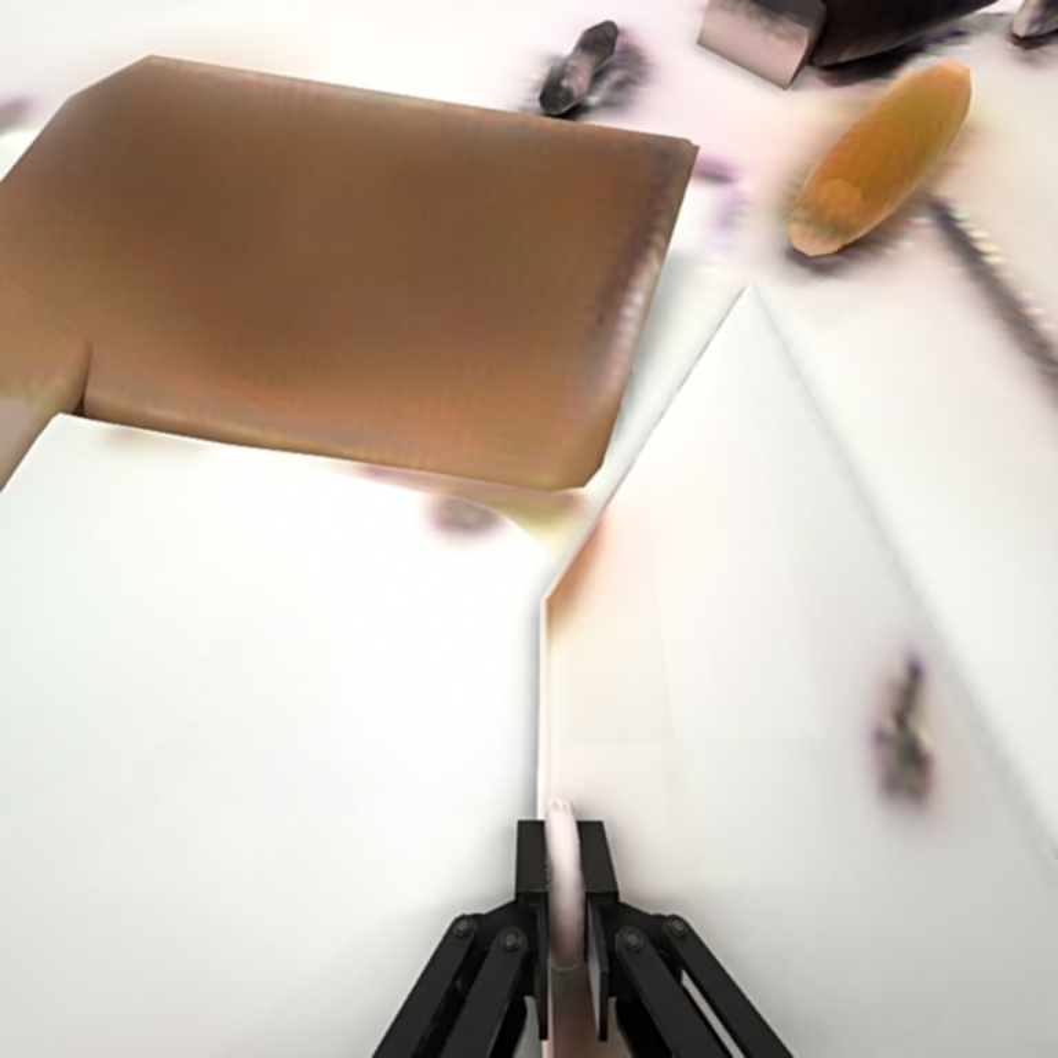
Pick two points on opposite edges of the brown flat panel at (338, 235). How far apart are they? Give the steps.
Real size ~ 15.7 cm
Edge pixels: (304, 454), (362, 88)
Size in pixels = sqrt((362 - 304)**2 + (454 - 88)**2) = 371 px
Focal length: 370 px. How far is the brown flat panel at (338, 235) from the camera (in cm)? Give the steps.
Depth = focal length * real size / size in pixels = 370 * 15.7 / 371 = 15.7 cm
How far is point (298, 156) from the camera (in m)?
0.16
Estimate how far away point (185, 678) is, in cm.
12.4
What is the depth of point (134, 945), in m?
0.10
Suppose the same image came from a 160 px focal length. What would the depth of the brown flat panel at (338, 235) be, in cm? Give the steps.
Depth = focal length * real size / size in pixels = 160 * 15.7 / 371 = 6.8 cm
